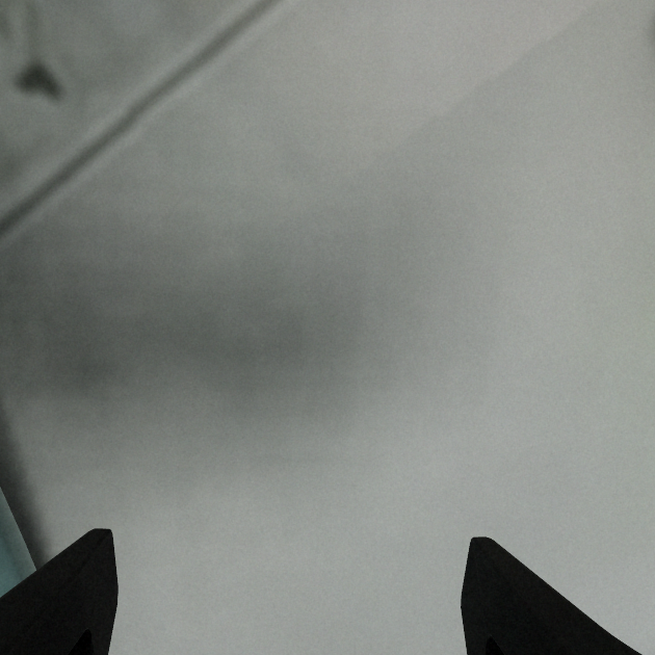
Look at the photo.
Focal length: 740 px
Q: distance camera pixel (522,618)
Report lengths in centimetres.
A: 8.8cm
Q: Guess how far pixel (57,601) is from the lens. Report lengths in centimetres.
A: 8.6cm
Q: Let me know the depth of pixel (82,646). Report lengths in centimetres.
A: 10.0cm
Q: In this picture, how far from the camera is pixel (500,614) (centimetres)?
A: 9.6cm
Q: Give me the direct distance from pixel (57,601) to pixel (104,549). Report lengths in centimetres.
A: 2.0cm
